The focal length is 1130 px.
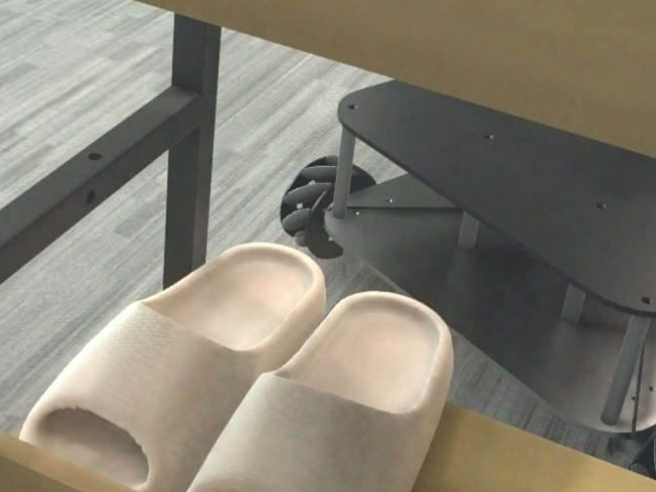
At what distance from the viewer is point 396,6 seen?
37.8cm

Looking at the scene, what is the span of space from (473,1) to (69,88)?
1.836m

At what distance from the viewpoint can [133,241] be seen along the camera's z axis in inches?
68.21

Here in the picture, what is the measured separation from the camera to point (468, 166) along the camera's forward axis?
1.387m

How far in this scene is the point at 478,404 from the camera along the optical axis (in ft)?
4.951

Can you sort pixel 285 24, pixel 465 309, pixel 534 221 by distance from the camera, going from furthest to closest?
pixel 465 309 > pixel 534 221 > pixel 285 24

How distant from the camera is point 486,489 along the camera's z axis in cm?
72.7

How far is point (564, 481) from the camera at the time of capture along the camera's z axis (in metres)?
0.739

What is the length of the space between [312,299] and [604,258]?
21.47 inches

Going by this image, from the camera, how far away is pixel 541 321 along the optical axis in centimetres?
143.0

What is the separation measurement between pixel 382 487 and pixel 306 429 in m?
0.056

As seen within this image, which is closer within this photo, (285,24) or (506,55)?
(506,55)

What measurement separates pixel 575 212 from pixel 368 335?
23.42 inches

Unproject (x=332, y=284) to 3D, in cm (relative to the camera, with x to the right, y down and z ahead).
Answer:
(0.7, 5.8, 169.2)

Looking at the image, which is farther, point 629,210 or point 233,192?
point 233,192

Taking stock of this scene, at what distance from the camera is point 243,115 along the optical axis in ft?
6.855

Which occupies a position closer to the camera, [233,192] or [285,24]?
[285,24]

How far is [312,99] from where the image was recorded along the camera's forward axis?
216.8 centimetres

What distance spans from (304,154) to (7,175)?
0.509m

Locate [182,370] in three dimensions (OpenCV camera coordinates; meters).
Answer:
(-0.088, 0.075, 0.689)

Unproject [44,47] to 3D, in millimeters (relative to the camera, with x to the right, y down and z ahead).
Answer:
(-567, -397, 2240)

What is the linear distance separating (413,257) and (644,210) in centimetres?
31.9

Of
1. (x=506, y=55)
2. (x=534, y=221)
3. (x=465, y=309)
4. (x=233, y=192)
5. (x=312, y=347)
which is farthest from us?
(x=233, y=192)
